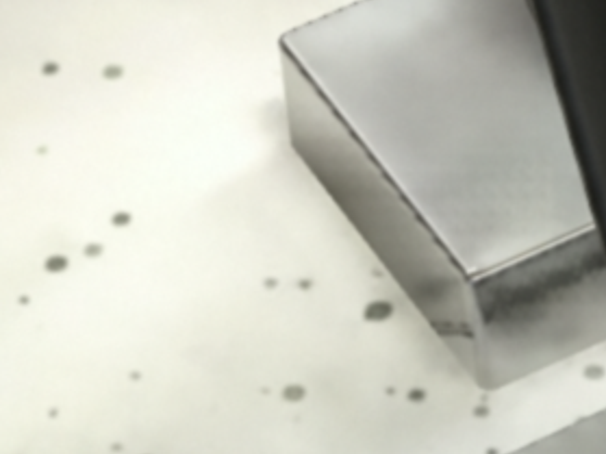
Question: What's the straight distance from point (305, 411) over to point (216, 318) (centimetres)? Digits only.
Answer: 1.9

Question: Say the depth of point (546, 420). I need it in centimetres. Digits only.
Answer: 66.7

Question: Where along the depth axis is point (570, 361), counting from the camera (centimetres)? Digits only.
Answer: 67.3

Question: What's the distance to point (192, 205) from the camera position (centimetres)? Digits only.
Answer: 70.0

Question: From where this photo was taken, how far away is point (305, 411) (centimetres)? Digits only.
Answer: 67.3

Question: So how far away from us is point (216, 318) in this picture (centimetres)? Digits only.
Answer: 68.6

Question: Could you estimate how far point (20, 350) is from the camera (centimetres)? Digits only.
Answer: 68.6

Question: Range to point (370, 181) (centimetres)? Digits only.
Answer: 68.1

